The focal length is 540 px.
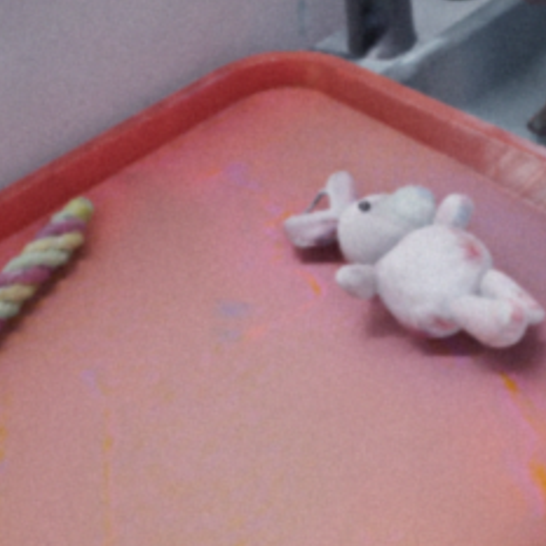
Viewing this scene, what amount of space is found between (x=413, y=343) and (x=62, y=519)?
132 millimetres

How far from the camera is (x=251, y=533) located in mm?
164

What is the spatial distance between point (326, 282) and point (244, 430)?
68mm

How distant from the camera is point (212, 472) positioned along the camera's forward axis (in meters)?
0.18

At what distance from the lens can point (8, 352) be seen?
0.780 ft

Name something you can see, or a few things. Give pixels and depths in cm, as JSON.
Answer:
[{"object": "plush bunny", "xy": [430, 294], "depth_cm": 16.9}]

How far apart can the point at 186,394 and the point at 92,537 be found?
53 mm

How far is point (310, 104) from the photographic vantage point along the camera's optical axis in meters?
0.30

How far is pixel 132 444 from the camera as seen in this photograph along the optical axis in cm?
19.4

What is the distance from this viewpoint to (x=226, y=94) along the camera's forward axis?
0.32 m

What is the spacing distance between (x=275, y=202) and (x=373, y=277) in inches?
3.50

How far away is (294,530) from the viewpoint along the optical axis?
0.528ft

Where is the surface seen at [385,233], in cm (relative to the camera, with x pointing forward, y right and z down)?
(18.6, 4.1, -1.4)

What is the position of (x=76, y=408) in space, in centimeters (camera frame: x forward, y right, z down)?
(21.0, -7.2, 5.1)

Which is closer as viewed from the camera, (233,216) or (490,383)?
(490,383)

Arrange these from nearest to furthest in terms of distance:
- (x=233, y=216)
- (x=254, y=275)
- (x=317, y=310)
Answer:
(x=317, y=310) < (x=254, y=275) < (x=233, y=216)

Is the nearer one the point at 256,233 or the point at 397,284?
the point at 397,284

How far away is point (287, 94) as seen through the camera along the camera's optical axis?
0.32 m
